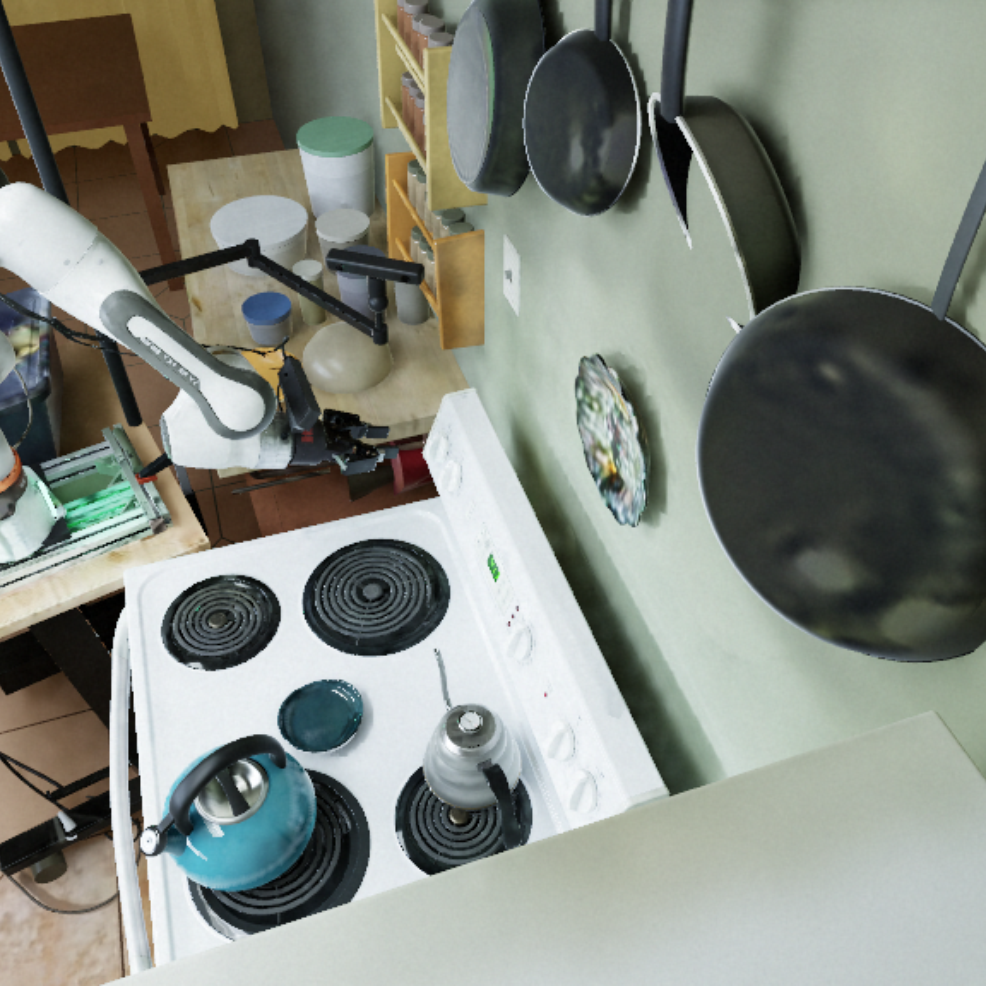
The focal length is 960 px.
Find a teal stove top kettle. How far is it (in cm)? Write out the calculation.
Pixel: (281, 837)
Endpoints: (197, 883), (282, 746)
Apparent size = √((282 − 197)² + (883 − 746)²) = 161 px
True size ≈ 19.6 cm
Distance from the camera = focal length × true size ÷ apparent size = 960 × 19.6 ÷ 161 = 116.9 cm
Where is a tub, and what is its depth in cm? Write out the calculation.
Pixel: (343, 148)
Endpoints: (303, 168), (373, 165)
Apparent size = √((373 − 303)² + (168 − 165)²) = 70 px
True size ≈ 16.7 cm
Distance from the camera = focal length × true size ÷ apparent size = 960 × 16.7 ÷ 70 = 229.0 cm
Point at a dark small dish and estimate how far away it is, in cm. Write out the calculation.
Pixel: (329, 704)
Endpoints: (277, 717), (362, 717)
Apparent size = 362 − 277 = 85 px
True size ≈ 12.6 cm
Distance from the camera = focal length × true size ÷ apparent size = 960 × 12.6 ÷ 85 = 142.3 cm
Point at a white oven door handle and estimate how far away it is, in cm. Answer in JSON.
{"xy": [118, 747], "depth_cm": 149.5}
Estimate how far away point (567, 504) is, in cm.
151.9
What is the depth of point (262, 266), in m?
1.923
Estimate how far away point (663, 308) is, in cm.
102.6
